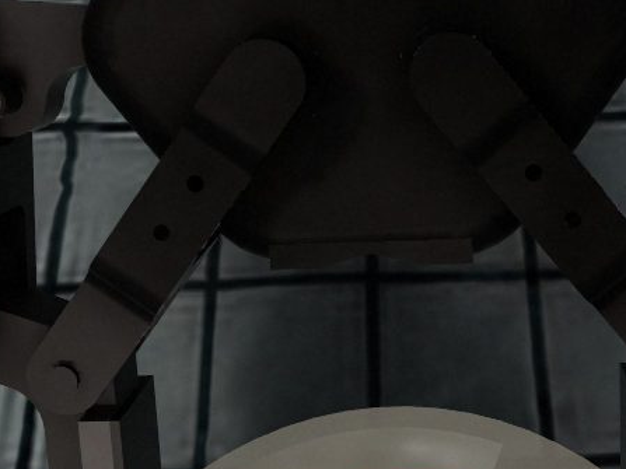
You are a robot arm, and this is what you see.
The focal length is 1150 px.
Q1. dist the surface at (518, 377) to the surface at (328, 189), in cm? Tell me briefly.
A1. The surface at (518, 377) and the surface at (328, 189) sit about 10.5 cm from each other.

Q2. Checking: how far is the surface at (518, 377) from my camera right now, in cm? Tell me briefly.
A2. The camera sees the surface at (518, 377) at a depth of 25.9 cm.

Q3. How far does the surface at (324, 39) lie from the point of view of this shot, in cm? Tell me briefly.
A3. The depth of the surface at (324, 39) is 16.8 cm.

